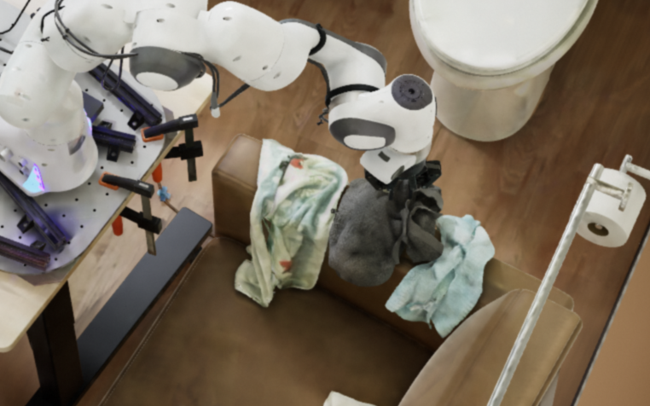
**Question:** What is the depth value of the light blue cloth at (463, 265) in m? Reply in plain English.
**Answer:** Close to 4.37 meters.

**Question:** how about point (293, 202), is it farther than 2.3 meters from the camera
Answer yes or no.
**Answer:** yes

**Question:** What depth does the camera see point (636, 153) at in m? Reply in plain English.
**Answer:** 5.33 meters from the camera.

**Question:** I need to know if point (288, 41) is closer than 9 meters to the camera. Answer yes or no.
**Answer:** yes

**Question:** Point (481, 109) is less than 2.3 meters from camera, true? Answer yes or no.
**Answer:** no

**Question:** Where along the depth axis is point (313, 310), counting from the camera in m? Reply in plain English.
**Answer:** Looks like 4.62 meters.

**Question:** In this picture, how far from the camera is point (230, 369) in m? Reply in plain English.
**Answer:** Approximately 4.53 meters.

